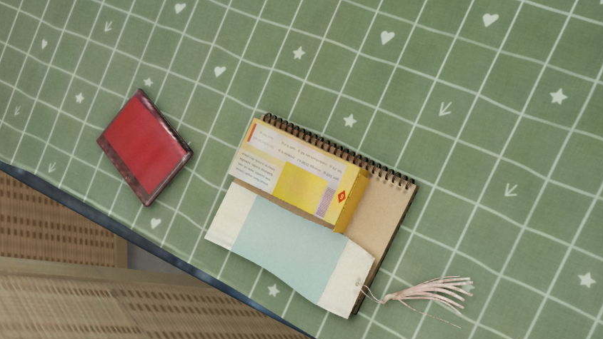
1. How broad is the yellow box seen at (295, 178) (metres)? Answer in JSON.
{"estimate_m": 0.067}
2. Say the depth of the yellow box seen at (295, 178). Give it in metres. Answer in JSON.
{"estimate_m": 0.985}
